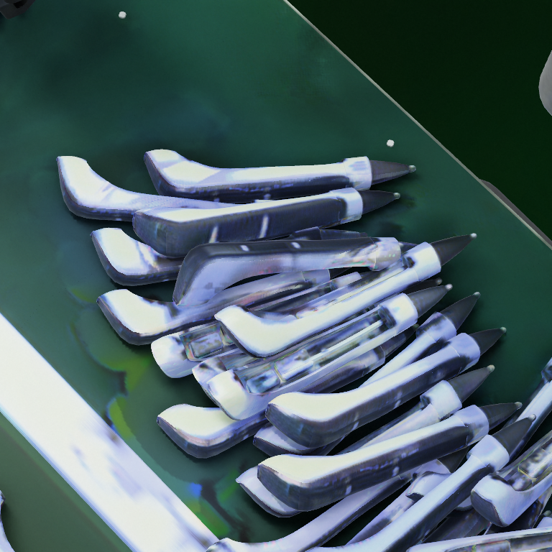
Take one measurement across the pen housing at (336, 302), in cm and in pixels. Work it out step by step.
True span ≈ 14.8 cm
Opposite edges: (230, 337), (440, 268)
Span in the image = √((440 - 230)² + (337 - 268)²) = 221 px
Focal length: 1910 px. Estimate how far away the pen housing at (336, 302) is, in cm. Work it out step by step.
Depth = focal length · true span / span in the image = 1910 · 14.8 / 221 = 127.9 cm
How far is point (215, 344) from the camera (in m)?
1.234
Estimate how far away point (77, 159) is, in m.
1.263
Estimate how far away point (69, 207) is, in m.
1.262
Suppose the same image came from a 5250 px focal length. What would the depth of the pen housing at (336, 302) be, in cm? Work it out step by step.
Depth = focal length · true span / span in the image = 5250 · 14.8 / 221 = 351.6 cm
